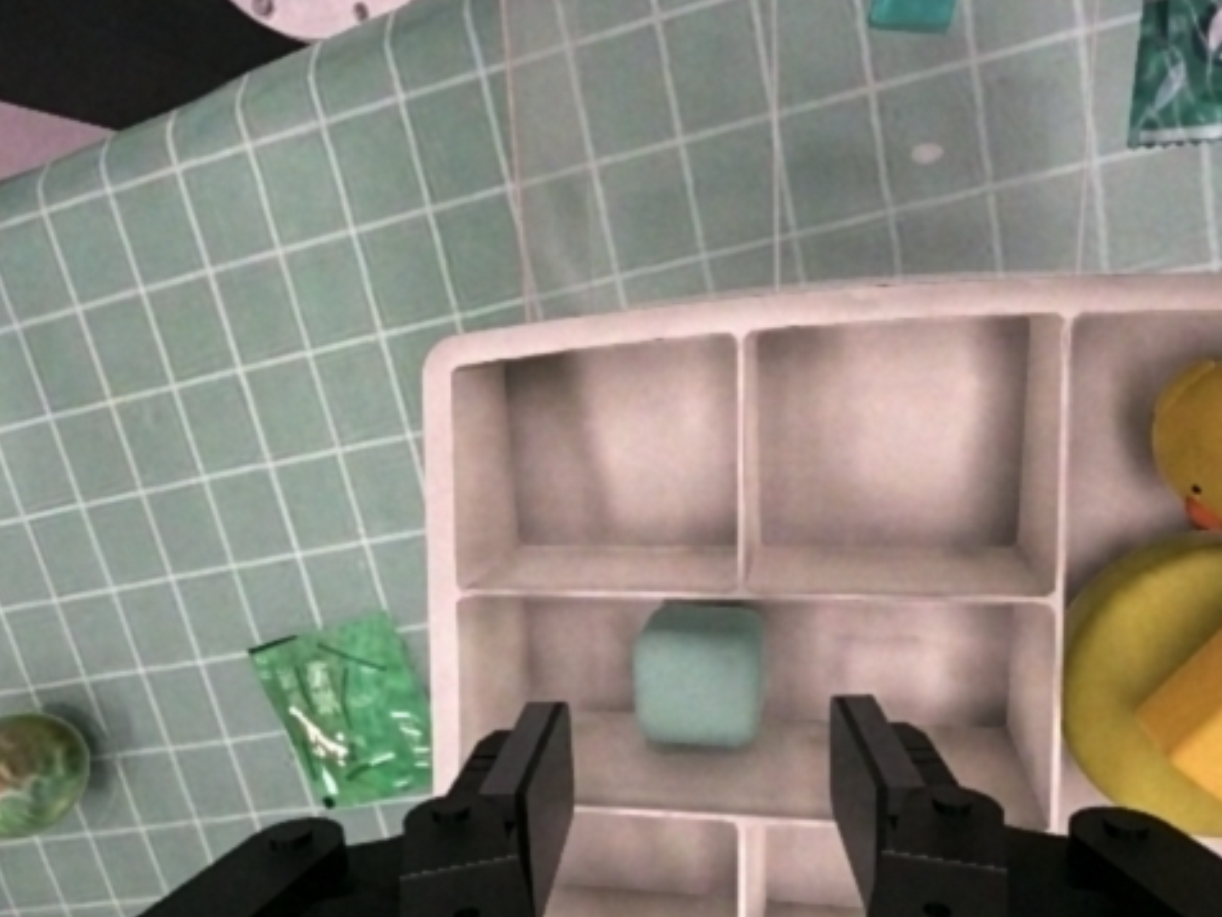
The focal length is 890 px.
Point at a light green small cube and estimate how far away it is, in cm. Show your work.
Pixel: (705, 674)
Edges: (699, 607), (699, 744)
Apparent size = 744 - 607 = 137 px
Physical size: about 3.1 cm
Depth = focal length * physical size / apparent size = 890 * 3.1 / 137 = 20.1 cm
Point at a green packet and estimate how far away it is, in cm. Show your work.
Pixel: (382, 723)
Edges: (316, 630), (393, 796)
Apparent size = sqrt((393 - 316)^2 + (796 - 630)^2) = 183 px
Physical size: about 10.0 cm
Depth = focal length * physical size / apparent size = 890 * 10.0 / 183 = 48.6 cm
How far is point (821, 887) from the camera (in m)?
0.229
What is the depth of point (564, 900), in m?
0.236
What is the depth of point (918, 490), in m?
0.199
